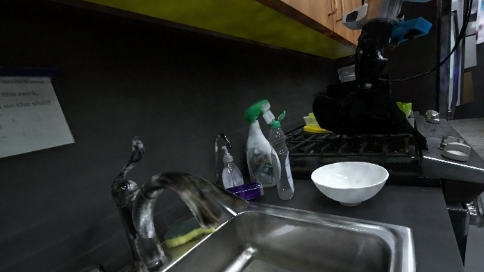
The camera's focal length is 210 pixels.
distance from camera to the faucet spout: 23.1 centimeters
closer: the black cloth or the faucet seen at column 153, row 261: the faucet
real distance the faucet seen at column 153, row 261 to the clear dish soap bottle seen at column 287, row 179: 34.9 centimeters
the white bowl seen at column 345, row 184 measured width: 14.1 centimeters
camera-to-clear dish soap bottle seen at column 287, row 179 distance: 57.1 centimeters
